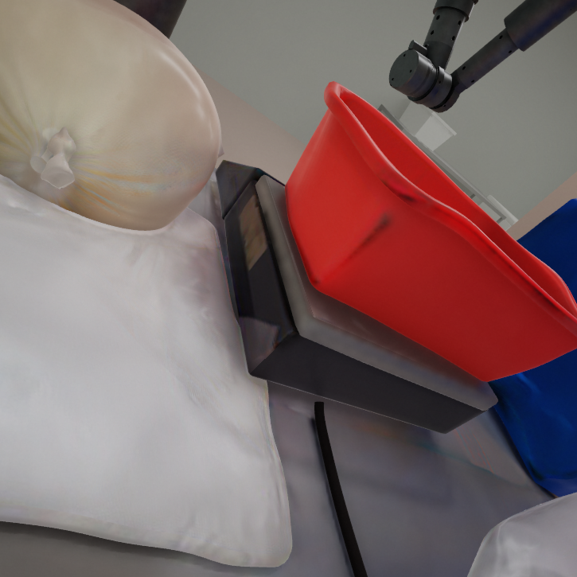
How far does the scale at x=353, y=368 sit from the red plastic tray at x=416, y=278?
They're about 0.081 m apart.
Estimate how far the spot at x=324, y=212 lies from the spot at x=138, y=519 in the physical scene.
Close to 0.228 m.
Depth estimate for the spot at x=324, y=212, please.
0.310 m or so.
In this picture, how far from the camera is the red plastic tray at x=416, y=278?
It's about 0.299 m away.
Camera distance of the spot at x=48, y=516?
Somewhere near 0.161 m.
